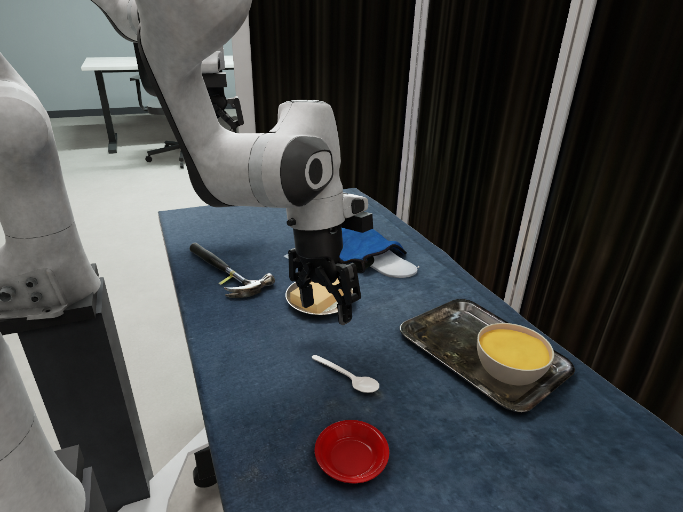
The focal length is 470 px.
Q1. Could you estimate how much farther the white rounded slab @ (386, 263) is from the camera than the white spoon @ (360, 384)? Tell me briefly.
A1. The gap is 33.1 centimetres.

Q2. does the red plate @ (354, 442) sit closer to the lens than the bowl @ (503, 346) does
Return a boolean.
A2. True

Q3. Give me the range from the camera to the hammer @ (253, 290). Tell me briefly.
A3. 94.3 centimetres from the camera.

